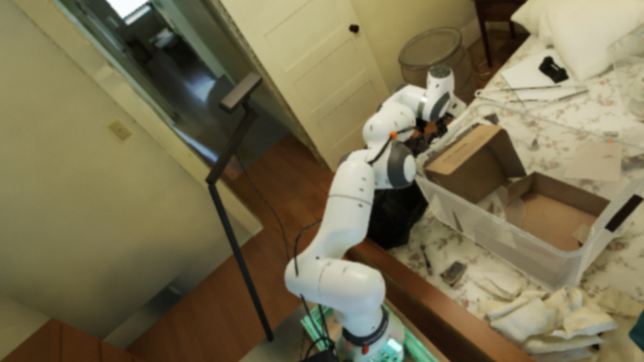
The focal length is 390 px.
Q: Is the white flat board near (521, 71) more distant from the camera than 100 cm? Write 1 for yes and 0 for no.
A: 1
Q: For the surface at (151, 126) and the clear plastic bin near (610, 167), which is farther from the camera?
A: the surface at (151, 126)
Q: Find the depth of the surface at (90, 184).
A: 224 cm
Q: What's the front-to-back distance from the crumpled off-white cloth near (506, 291) to the surface at (594, 1), relative to the camera?
A: 37 cm
Q: please estimate depth for the surface at (215, 240)
A: 284 cm
